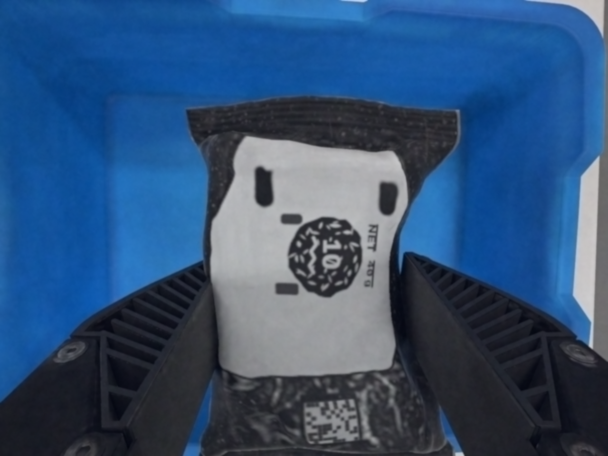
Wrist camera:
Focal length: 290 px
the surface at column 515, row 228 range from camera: 18.2 cm
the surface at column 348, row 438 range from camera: 8.0 cm
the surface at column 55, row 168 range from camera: 16.8 cm
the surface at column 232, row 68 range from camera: 17.8 cm
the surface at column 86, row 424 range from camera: 4.4 cm
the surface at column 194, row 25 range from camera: 14.8 cm
